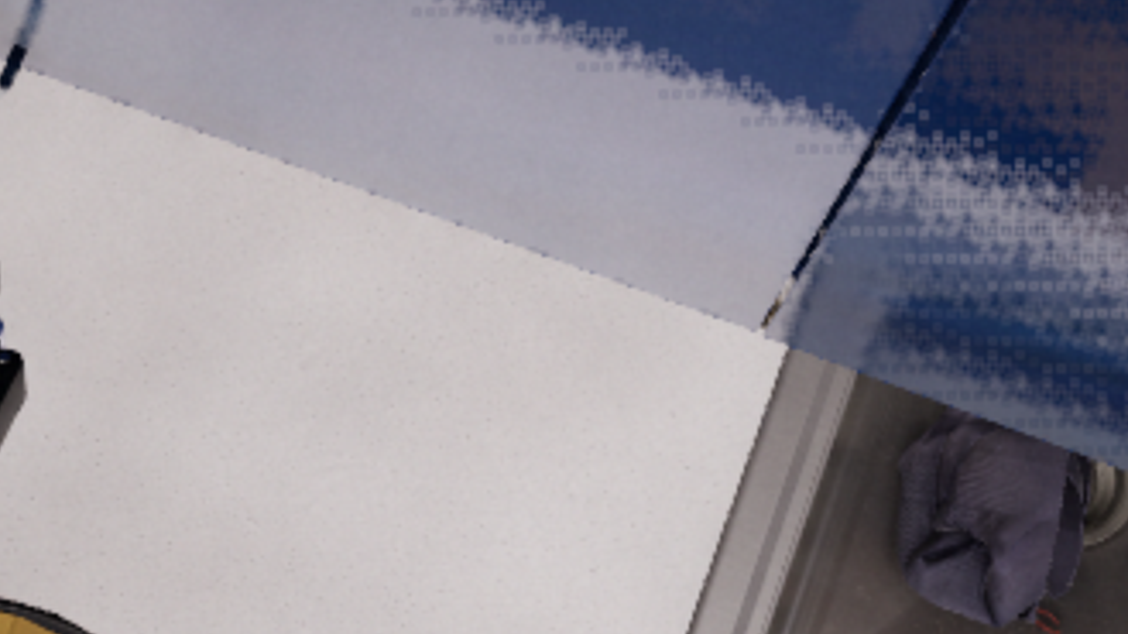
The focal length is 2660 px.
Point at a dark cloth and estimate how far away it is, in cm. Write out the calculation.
Pixel: (1013, 536)
Edge pixels: (901, 494), (1083, 551)
Span in pixels = sqrt((1083 - 901)^2 + (551 - 494)^2) = 191 px
Real span: about 13.3 cm
Depth = focal length * real span / span in pixels = 2660 * 13.3 / 191 = 185.2 cm
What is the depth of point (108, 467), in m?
1.859
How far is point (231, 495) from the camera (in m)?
1.850
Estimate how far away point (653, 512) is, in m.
1.832
